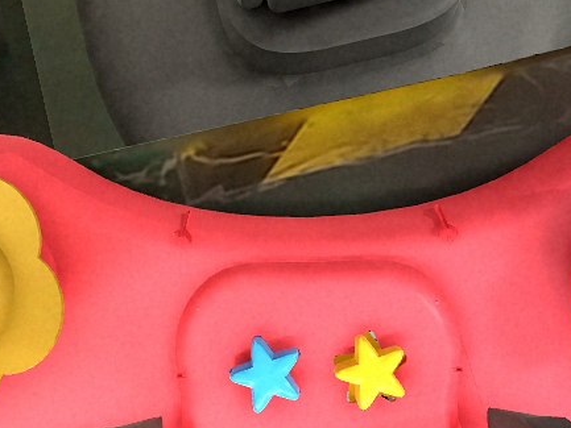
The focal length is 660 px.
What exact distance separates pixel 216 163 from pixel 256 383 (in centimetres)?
8.7

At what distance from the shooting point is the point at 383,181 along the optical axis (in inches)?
9.95

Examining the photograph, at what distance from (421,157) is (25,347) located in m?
0.15

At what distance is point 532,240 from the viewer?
0.23 metres

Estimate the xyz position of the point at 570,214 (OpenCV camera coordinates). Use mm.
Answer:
(98, 0, 228)

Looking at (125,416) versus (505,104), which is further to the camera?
(505,104)

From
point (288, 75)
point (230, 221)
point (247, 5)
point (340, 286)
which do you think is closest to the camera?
point (340, 286)

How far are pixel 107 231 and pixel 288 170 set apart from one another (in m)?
0.07

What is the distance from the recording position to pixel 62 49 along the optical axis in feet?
3.14

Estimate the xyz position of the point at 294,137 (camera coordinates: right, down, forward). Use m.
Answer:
(0.004, -0.029, 0.254)

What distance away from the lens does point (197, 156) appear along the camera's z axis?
25.4 centimetres

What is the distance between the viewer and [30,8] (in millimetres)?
961

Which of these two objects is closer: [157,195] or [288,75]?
[157,195]

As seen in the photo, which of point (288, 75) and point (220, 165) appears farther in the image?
point (288, 75)

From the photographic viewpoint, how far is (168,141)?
254 millimetres

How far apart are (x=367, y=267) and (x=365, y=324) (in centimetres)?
1.9

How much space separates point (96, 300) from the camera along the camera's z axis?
22.7 cm

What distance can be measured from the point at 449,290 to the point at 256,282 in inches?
2.60

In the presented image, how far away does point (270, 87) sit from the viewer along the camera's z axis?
68.3 centimetres

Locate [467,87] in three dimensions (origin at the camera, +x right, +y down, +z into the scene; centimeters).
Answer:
(7.0, -4.9, 25.4)

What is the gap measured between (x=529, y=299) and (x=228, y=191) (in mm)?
115

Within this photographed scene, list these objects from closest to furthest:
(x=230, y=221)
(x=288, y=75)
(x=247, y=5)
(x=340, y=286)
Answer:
(x=340, y=286), (x=230, y=221), (x=247, y=5), (x=288, y=75)

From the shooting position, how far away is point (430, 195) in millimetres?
252
